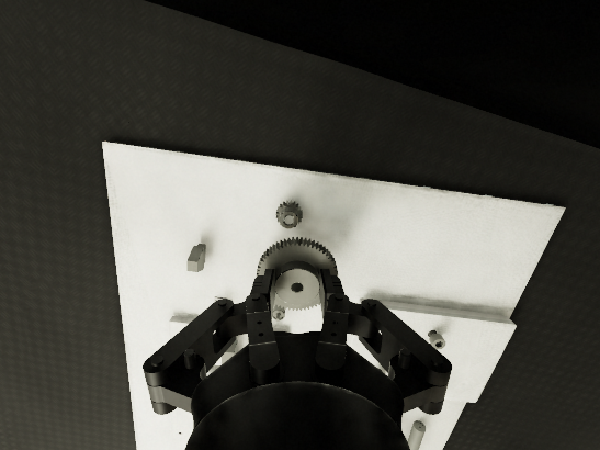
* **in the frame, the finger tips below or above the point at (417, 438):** above
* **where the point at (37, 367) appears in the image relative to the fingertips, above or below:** below
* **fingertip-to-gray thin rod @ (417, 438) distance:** 275 mm
